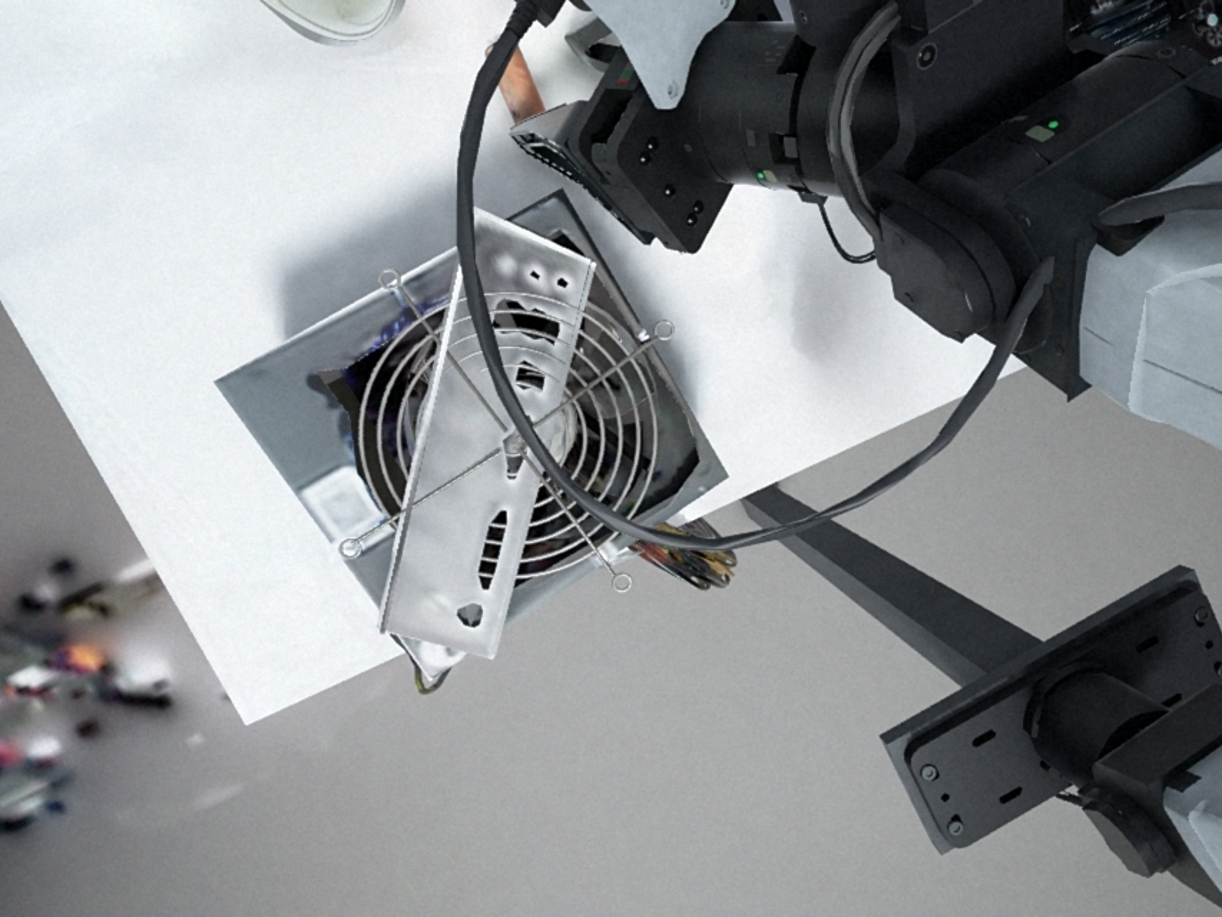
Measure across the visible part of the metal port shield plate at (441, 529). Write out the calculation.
Actual size: about 4.6 cm
Edges: (415, 443), (531, 469)
Size in the image = sqrt((531 - 415)^2 + (469 - 443)^2) = 119 px
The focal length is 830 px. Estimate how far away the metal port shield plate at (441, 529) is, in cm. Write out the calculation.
Distance = focal length * actual size / size in the image = 830 * 4.6 / 119 = 32.1 cm
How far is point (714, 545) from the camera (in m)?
0.277
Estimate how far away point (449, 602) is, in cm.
33.5
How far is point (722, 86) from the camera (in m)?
0.291
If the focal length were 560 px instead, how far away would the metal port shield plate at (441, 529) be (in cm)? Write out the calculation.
Distance = focal length * actual size / size in the image = 560 * 4.6 / 119 = 21.6 cm
